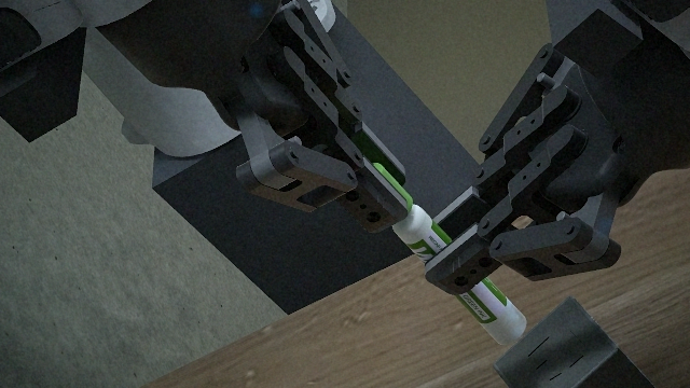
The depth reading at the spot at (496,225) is eight hundred seventy-one millimetres.
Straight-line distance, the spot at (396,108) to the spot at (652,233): four hundred forty-eight millimetres.
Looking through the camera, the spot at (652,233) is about one thousand sixty-one millimetres away.
